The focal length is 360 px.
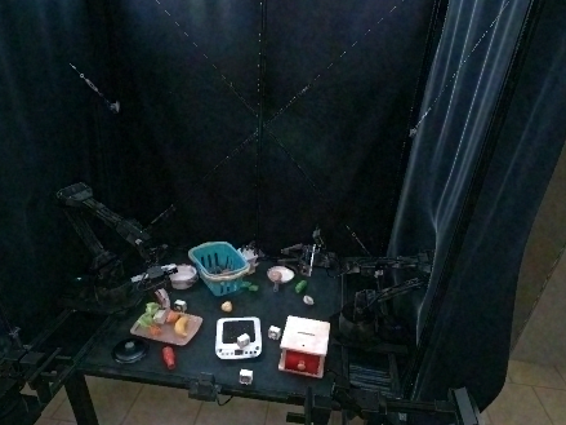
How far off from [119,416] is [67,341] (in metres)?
0.80

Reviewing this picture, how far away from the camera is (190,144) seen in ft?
5.23

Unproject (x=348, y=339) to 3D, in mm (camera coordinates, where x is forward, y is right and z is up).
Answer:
(1267, 238, -459)

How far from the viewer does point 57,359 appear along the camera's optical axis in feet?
2.75

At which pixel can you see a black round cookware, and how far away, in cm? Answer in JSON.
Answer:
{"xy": [136, 348], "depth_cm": 120.2}

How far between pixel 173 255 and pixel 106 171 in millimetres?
474

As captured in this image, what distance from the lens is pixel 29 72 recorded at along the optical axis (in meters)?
1.15

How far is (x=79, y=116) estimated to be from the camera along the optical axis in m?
1.35

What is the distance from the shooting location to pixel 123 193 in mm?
1687

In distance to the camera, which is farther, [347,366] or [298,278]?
[298,278]

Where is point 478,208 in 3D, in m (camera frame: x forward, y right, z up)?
(0.791, 0.438, 0.007)

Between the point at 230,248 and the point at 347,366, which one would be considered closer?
the point at 347,366

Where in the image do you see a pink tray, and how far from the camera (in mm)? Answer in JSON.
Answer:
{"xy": [191, 332], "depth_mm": 1282}

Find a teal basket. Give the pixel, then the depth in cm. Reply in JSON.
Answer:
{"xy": [195, 256], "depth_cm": 157.2}

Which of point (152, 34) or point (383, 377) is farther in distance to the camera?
point (152, 34)

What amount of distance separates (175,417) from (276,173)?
1319mm

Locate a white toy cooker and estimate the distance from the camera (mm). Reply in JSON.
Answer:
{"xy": [244, 324], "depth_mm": 1303}

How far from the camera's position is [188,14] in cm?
140.0

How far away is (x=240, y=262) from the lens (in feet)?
5.05

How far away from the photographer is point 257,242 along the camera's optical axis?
172.0cm

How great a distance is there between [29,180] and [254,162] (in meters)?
0.79
